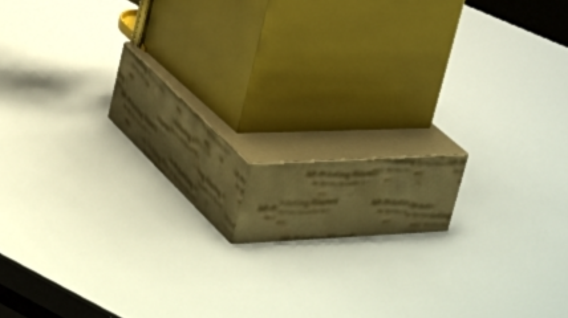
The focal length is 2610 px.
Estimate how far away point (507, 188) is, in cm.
228.5
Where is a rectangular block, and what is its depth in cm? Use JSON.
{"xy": [321, 187], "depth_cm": 208.9}
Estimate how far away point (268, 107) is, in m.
2.10
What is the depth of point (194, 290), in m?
1.98
